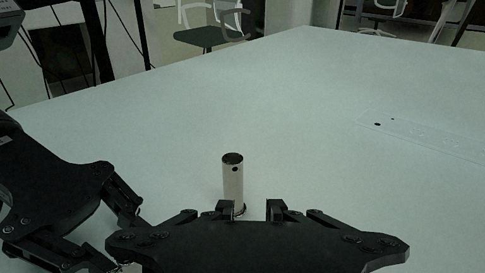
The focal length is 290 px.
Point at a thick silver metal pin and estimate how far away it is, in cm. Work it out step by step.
Pixel: (237, 181)
Opposite edges: (223, 186), (243, 185)
Span in the image = √((243 − 223)² + (186 − 185)²) = 20 px
True span ≈ 1.9 cm
Distance from the camera = focal length × true span / span in the image = 290 × 1.9 / 20 = 27.6 cm
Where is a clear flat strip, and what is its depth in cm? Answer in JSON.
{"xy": [477, 154], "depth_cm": 37.0}
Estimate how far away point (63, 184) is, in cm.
22.7
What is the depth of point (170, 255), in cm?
7.6
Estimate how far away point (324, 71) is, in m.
0.647
